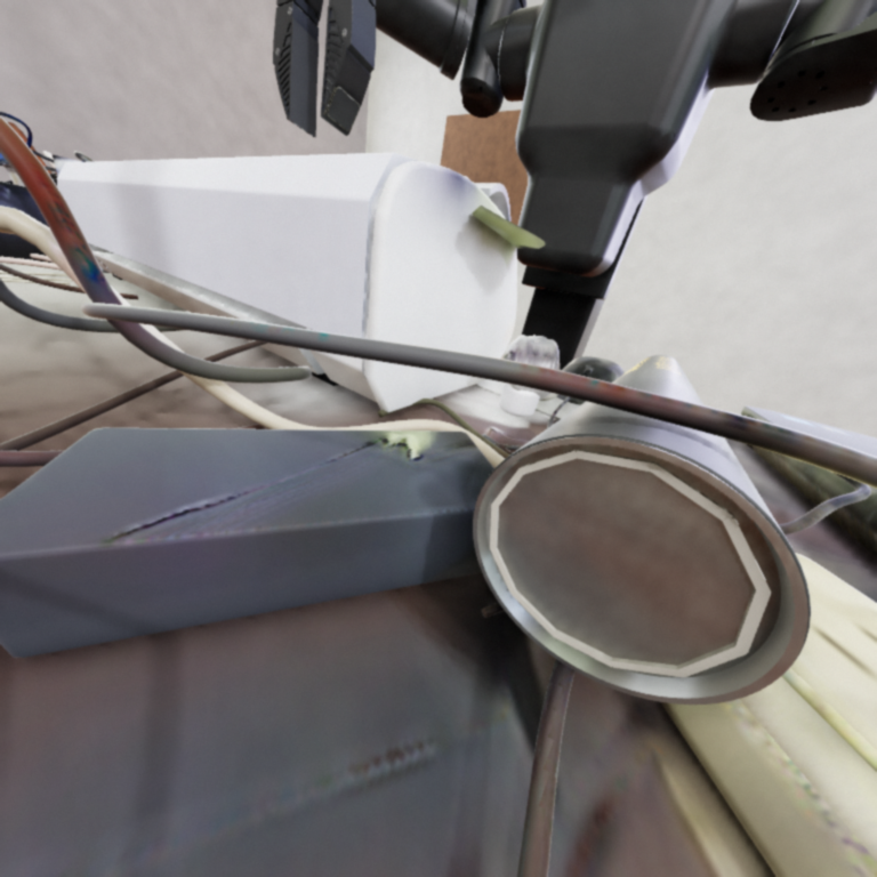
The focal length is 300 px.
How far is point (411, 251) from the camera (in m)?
0.144
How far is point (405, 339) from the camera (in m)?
0.167
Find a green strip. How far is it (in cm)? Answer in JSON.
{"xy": [507, 227], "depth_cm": 17.6}
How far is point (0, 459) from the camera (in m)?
0.076
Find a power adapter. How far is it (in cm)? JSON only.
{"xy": [359, 501], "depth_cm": 7.4}
